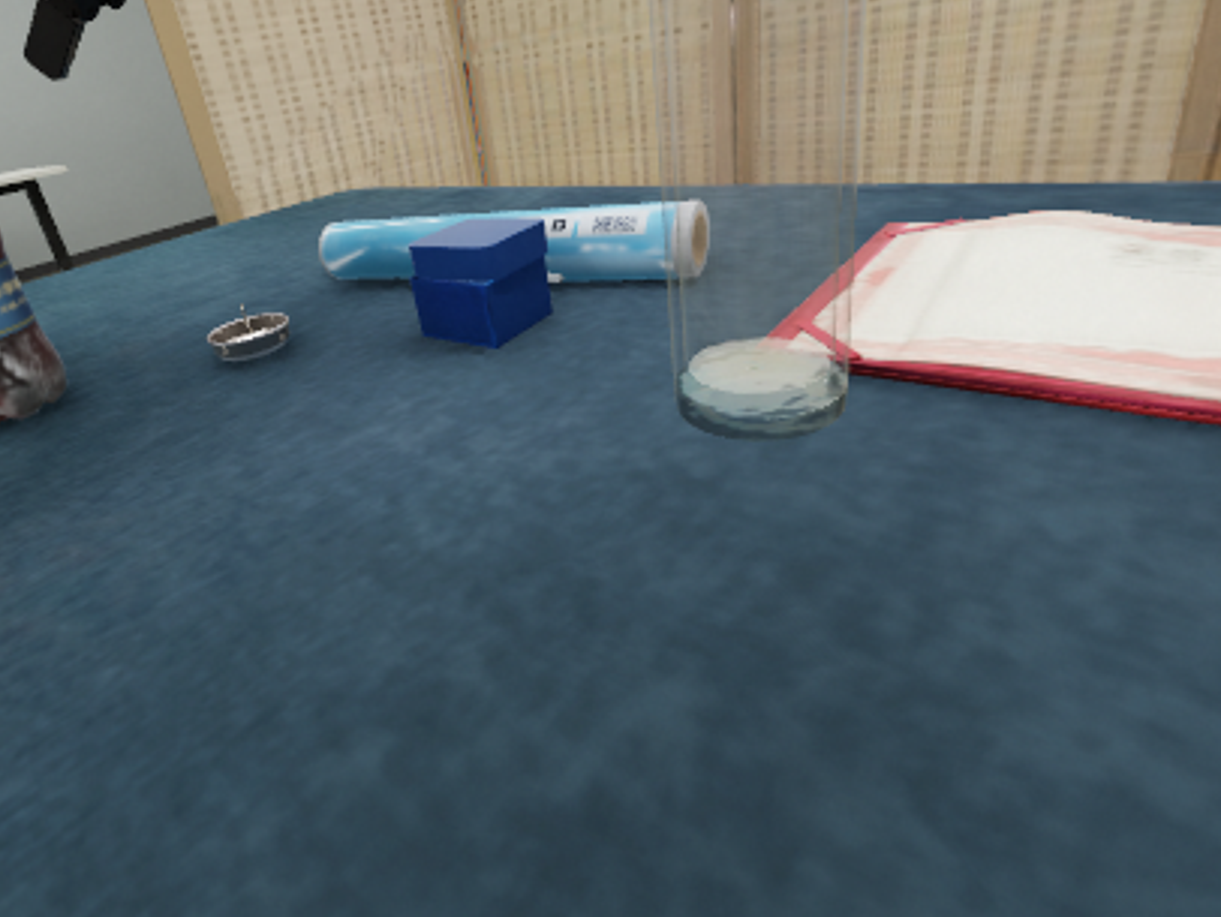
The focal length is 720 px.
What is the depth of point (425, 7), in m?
1.18
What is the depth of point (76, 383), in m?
0.47
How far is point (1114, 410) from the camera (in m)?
0.25
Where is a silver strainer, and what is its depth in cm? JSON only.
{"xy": [266, 344], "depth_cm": 44.8}
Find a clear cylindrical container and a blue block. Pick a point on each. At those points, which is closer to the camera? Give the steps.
Clear cylindrical container: at (744, 236), depth ≈ 23.8 cm
Blue block: at (461, 290), depth ≈ 39.6 cm
Depths: 23.8 < 39.6
Answer: clear cylindrical container
